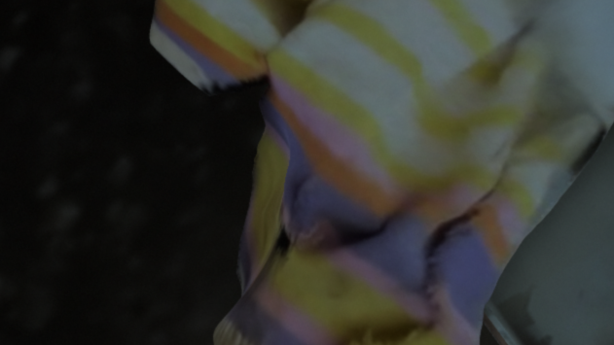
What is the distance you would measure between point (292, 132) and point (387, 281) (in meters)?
0.063

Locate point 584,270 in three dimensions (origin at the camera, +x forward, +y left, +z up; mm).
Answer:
(1069, -85, -30)

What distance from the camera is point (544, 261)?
3.518ft

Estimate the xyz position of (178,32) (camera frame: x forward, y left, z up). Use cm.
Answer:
(109.4, 4.0, 4.4)

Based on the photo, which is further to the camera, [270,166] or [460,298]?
[270,166]

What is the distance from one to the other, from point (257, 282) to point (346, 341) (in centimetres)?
4.2

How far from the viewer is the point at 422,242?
105.2 centimetres

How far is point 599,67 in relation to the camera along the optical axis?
1.064 m

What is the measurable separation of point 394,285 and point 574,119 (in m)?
0.075

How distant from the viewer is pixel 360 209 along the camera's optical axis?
106.2 centimetres

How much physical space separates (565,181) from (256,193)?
127mm

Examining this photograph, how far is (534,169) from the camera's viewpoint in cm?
105.7

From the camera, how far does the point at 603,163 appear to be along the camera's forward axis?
107.7 cm

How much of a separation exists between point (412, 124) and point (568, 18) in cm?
5.9

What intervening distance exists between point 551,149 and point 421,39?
53 millimetres

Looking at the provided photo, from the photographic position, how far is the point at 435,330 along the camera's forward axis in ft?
3.442

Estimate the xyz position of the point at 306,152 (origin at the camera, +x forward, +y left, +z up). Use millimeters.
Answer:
(1077, 0, 6)

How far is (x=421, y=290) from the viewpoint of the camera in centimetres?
105.0

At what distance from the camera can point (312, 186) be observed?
106.8cm

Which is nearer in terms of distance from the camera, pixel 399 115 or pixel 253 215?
pixel 399 115
